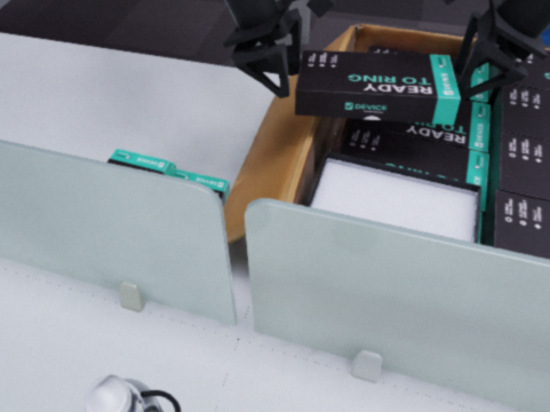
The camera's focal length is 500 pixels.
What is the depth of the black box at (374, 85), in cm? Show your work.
True span ≈ 19.7 cm
Edges: (296, 82), (458, 90)
Apparent span = √((458 − 296)² + (90 − 82)²) = 162 px
Depth = focal length × true span / apparent span = 500 × 19.7 / 162 = 60.8 cm
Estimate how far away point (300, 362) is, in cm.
67.6
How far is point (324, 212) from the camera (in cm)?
46.8
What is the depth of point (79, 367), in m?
0.689
